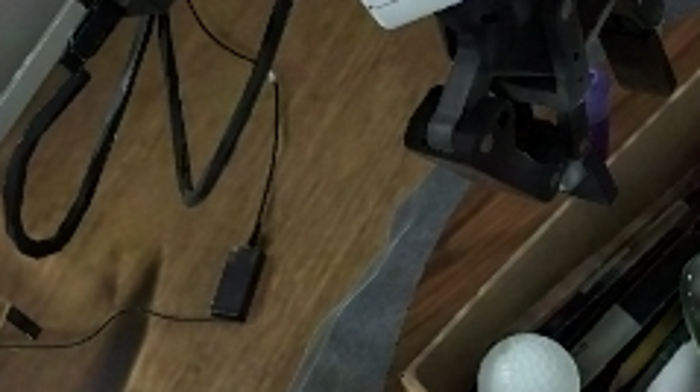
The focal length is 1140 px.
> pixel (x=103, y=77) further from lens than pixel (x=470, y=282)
yes
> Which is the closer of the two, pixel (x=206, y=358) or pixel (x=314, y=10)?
pixel (x=206, y=358)
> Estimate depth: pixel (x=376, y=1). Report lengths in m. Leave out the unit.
0.24
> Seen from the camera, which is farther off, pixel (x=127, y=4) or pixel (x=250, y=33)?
pixel (x=250, y=33)
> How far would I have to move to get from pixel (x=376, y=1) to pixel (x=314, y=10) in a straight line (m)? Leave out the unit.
1.71
